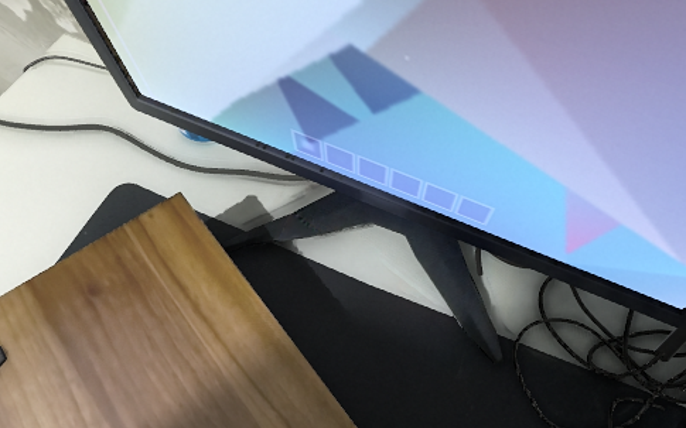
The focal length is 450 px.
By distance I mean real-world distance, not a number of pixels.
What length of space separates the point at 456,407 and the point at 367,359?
9.3cm

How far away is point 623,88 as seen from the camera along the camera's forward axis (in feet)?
0.72

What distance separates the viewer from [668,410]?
37.5cm

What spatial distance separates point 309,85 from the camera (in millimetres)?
327

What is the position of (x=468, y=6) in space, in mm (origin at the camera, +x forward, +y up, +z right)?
(226, 96, 63)

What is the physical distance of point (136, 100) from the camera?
1.480 ft

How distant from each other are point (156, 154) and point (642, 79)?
0.48 meters

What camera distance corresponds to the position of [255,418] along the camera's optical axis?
320 mm

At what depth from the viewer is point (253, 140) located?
41.8cm

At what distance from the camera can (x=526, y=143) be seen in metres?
0.27

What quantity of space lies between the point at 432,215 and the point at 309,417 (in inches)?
7.42

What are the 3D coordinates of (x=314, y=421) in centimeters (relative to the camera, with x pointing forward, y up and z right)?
(31.7, -15.6, -1.8)

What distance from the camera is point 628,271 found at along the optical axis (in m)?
0.32

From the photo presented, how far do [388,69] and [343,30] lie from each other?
34mm

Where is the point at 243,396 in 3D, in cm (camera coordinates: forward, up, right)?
(32.9, -14.0, -7.1)

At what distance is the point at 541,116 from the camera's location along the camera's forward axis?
0.25 m

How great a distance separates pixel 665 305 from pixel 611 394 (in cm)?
11.2
